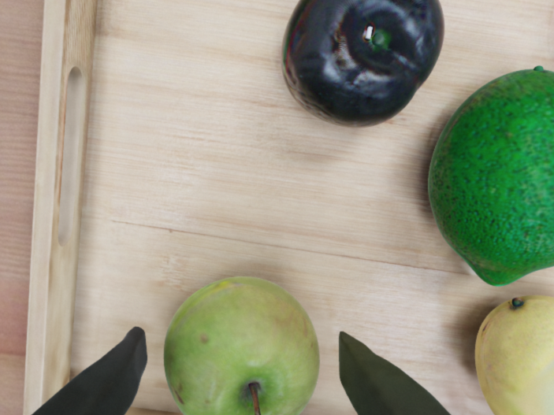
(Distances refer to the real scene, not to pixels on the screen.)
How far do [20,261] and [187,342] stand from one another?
0.11m

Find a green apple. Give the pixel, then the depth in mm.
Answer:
(221, 369), 156 mm

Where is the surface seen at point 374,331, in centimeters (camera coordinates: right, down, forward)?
(5.2, 6.7, 22.7)

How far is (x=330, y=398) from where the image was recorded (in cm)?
23.3

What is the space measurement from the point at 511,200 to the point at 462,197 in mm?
16

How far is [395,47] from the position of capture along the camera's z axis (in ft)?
0.48

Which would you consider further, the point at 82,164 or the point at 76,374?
the point at 76,374

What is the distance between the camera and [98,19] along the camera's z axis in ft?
0.61

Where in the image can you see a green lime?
(540, 140)

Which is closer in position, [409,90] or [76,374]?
[409,90]

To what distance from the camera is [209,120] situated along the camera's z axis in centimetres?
20.0

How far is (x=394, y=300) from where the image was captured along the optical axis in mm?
225

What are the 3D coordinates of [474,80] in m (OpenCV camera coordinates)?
(0.095, -0.061, 0.206)

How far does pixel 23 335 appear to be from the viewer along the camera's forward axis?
21.7 centimetres

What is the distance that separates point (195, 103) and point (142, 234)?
0.235ft

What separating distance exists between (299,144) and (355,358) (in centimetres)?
10.3

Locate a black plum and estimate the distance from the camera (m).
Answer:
(384, 6), 0.140 m

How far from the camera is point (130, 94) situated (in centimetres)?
19.5

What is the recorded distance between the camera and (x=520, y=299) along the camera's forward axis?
197mm

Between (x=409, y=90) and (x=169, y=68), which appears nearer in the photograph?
(x=409, y=90)
